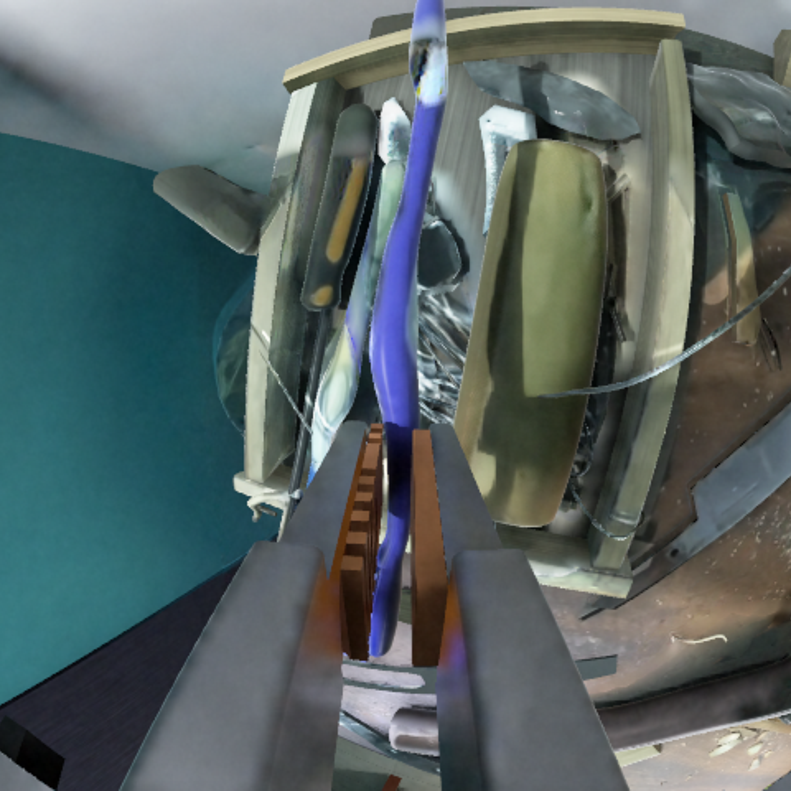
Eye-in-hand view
Which way, and how far, should the hand shift sideways to be centered on the large grey blade at 775,442?
(A) 14.4 cm left
(B) 14.4 cm right
(B)
